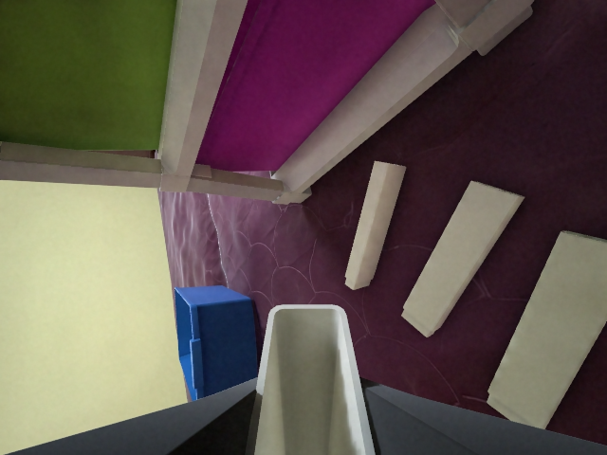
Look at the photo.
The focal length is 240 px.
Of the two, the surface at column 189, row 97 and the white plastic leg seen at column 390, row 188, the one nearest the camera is the surface at column 189, row 97.
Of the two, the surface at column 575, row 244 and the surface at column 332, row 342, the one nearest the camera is the surface at column 332, row 342.
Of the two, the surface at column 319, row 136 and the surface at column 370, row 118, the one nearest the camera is the surface at column 370, row 118.
